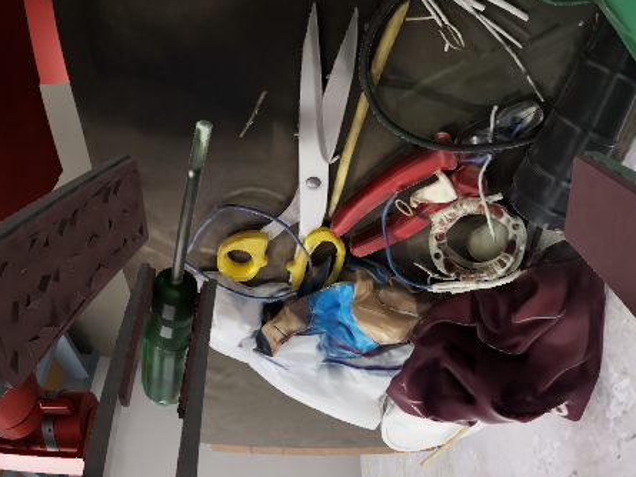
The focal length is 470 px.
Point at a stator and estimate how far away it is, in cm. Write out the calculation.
Pixel: (503, 243)
Edges: (434, 182), (473, 289)
Apparent span = √((473 − 434)² + (289 − 182)²) = 114 px
Real span ≈ 9.1 cm
Depth = focal length × real span ÷ apparent span = 470 × 9.1 ÷ 114 = 37.5 cm
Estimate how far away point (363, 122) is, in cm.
34.4
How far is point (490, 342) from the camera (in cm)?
35.9
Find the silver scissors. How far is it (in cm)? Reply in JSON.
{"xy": [325, 127], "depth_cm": 33.9}
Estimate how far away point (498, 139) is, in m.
0.34
